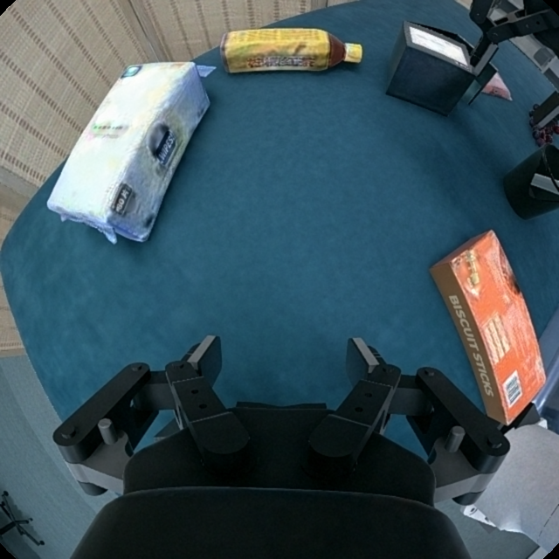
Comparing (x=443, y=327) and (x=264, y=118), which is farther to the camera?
(x=264, y=118)

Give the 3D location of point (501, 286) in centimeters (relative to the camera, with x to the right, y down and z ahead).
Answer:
(24.6, 0.8, 22.1)

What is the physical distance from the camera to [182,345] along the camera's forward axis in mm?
270

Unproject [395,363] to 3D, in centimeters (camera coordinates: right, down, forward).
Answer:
(12.6, 9.2, 26.1)

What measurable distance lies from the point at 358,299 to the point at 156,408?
223mm

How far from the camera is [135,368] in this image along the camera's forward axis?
3.79 inches

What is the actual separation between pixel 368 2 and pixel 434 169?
19.43 inches

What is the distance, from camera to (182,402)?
7.2 centimetres

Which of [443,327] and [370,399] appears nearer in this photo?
[370,399]

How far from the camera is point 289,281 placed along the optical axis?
0.901ft

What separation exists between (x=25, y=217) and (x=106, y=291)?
25.9 cm

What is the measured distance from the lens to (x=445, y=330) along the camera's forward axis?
0.262 m

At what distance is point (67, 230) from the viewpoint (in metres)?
0.293

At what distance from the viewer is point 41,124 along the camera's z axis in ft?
0.998

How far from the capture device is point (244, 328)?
0.271 meters

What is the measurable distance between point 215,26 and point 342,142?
0.501 metres

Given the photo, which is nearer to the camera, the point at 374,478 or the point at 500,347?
the point at 374,478
